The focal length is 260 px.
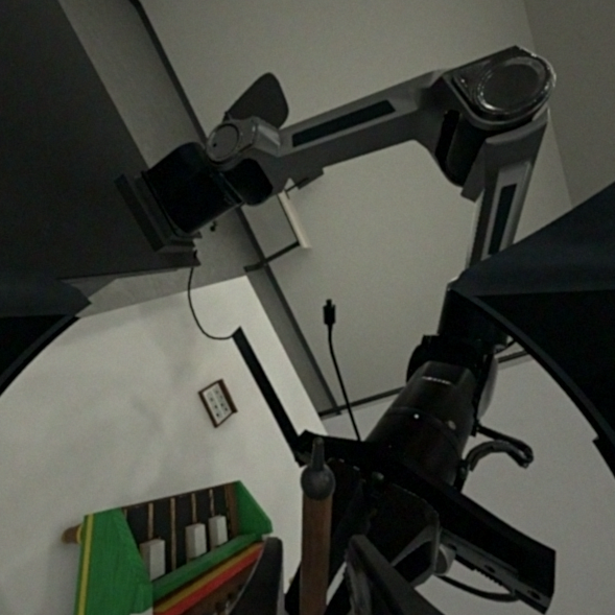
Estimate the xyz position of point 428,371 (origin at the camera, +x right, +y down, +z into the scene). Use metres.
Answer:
(0.103, 0.062, 0.237)

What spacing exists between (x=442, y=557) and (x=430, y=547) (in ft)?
0.261

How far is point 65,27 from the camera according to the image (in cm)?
42.3

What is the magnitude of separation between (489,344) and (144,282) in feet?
5.383

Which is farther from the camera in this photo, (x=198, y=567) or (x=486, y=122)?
(x=486, y=122)

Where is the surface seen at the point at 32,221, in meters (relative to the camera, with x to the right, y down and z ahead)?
(-0.257, -0.074, 0.230)

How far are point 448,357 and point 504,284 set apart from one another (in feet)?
0.882

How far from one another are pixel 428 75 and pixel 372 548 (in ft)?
1.345

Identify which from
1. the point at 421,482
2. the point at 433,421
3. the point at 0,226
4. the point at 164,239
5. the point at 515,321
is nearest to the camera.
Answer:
the point at 515,321

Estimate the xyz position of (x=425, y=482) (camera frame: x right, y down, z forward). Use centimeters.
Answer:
(6.2, 9.8, 13.7)

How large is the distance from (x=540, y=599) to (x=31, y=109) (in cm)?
55.8

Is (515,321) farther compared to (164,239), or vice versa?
(164,239)

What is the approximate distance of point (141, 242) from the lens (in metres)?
0.358

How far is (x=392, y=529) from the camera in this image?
11.6 cm

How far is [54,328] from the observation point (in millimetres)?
12

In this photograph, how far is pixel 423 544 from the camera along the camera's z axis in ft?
0.404

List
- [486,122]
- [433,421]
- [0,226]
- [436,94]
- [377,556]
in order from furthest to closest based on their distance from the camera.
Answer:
[436,94], [486,122], [0,226], [433,421], [377,556]

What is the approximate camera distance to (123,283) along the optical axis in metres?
1.300

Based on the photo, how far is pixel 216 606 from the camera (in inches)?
7.21

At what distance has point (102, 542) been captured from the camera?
15.9 centimetres

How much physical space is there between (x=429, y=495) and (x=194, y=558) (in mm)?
243

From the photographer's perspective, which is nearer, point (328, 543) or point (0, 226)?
point (328, 543)

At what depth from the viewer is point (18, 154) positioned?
24.9 centimetres
